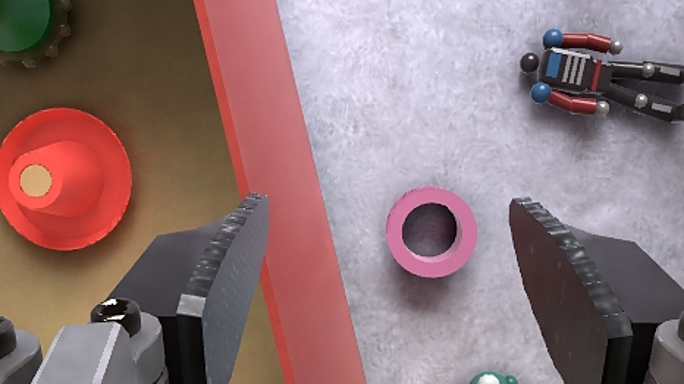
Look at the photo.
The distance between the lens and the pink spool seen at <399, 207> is twenty-eight centimetres.
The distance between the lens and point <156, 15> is twenty-nine centimetres.
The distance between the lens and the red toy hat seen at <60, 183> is twenty-seven centimetres.
